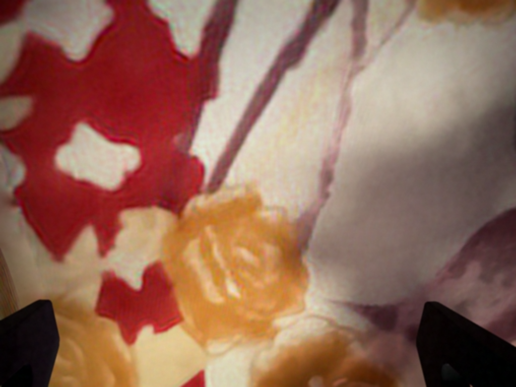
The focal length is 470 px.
Distance from the jaw tips to the spot at pixel (138, 81) along the approach axis?
Answer:
0.170 m
Distance from the jaw tips to the spot at pixel (226, 11) along the approach axis?
Answer:
0.165 m
Distance from the jaw tips to the spot at pixel (291, 80) along the approach axis?
Answer:
0.170 m
In which lateral direction, left or right, does the spot at pixel (138, 81) sit relative to the gripper?
Answer:
left
Determine the left-right offset of the spot at pixel (226, 11) from the fingertips.
Answer:
left 0.008 m
The spot at pixel (291, 80): lateral and vertical shift needed to align the TCP?
Answer:
right 0.027 m and up 0.018 m
on the wrist cam picture how far up or down is the spot at pixel (138, 81) from where the fingers aim
Answer:
up 0.017 m
